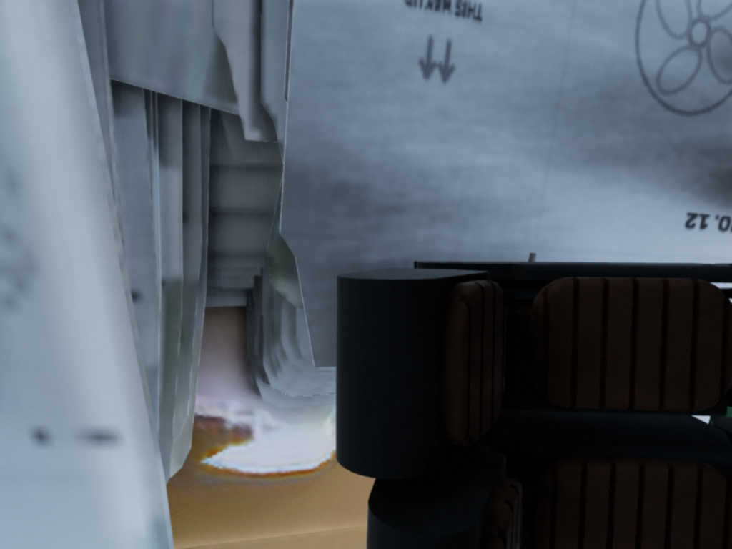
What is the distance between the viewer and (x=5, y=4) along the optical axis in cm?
7.3

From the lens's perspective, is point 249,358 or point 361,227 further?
point 249,358

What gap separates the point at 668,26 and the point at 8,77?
0.121 metres

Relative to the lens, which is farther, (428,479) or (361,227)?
(361,227)

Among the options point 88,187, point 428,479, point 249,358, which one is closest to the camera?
point 428,479

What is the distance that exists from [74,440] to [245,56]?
9.0cm

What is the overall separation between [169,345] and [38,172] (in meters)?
0.084

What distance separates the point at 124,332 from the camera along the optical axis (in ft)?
0.268

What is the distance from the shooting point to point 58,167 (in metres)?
0.077

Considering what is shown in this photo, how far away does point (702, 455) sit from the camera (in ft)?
0.218

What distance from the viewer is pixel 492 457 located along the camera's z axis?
0.063 metres

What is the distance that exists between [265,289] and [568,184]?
0.116 meters

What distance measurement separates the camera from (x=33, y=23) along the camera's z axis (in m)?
0.073

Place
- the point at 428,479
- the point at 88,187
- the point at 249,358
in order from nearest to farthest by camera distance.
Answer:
the point at 428,479 → the point at 88,187 → the point at 249,358

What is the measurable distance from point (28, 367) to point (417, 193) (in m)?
0.076

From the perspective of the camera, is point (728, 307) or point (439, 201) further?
point (439, 201)

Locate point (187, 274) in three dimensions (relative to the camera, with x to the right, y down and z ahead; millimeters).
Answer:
(-56, 0, 152)

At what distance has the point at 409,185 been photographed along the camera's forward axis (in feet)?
0.295

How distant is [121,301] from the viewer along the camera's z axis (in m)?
0.081

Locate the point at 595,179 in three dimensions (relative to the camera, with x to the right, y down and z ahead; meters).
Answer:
(0.048, -0.020, 0.101)

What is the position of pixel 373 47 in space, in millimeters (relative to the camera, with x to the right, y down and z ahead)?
(1, -39, 83)

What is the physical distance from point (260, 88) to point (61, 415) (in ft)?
0.271

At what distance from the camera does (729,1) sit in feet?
0.334
